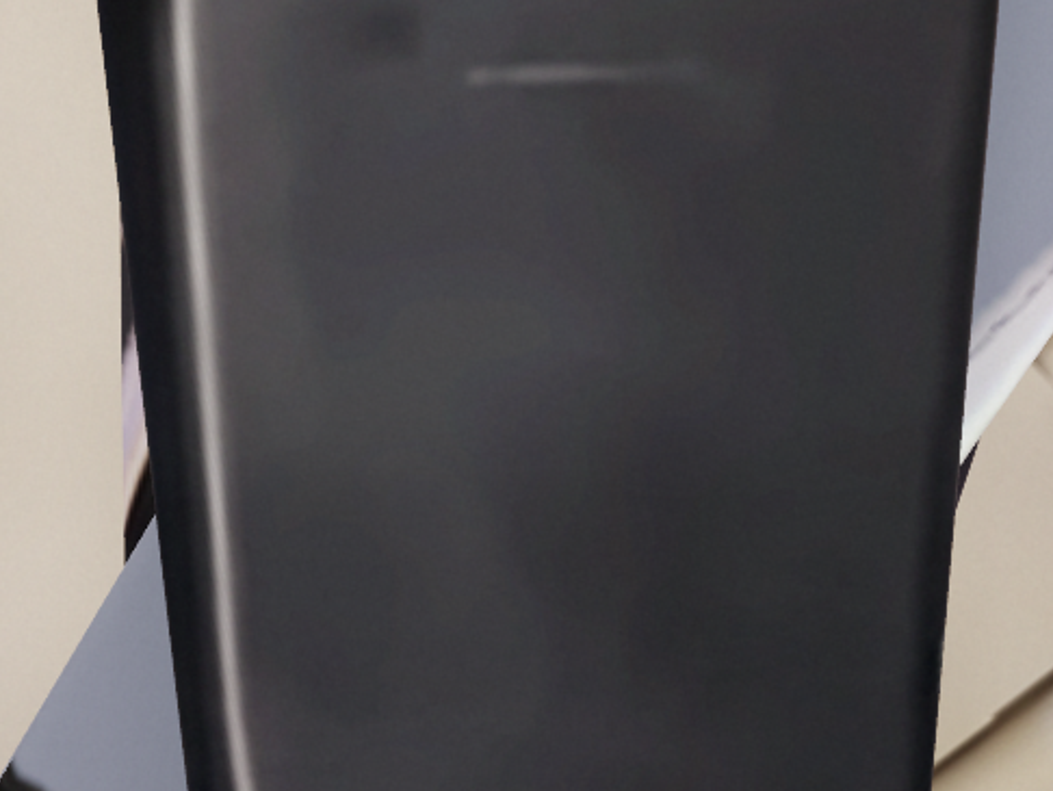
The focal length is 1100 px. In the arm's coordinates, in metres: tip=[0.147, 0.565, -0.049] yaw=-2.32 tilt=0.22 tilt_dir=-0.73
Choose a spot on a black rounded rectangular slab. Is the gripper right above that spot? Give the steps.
Black rounded rectangular slab: pixel (497, 213)
Going straight down, the gripper lands at: (505, 614)
Offset right in the image ≈ 0.001 m
Offset up in the image ≈ 0.037 m
Image right, in the arm's axes = (cos(yaw), sin(yaw)) = (cos(-2.32), sin(-2.32)) = (-0.681, -0.732)
Image up, in the arm's axes = (-sin(yaw), cos(yaw)) = (0.732, -0.681)
Move = offset right × image right + offset up × image up = 0.001 × (-0.681, -0.732) + 0.037 × (0.732, -0.681) = (0.026, -0.026) m
Goal = tip + move = (0.147, 0.565) + (0.026, -0.026) = (0.173, 0.539) m
Distance to move = √(0.026² + (-0.026)²) = 0.037 m
Lined up (within 0.02 m)? 0.037 ≥ 0.02, so no
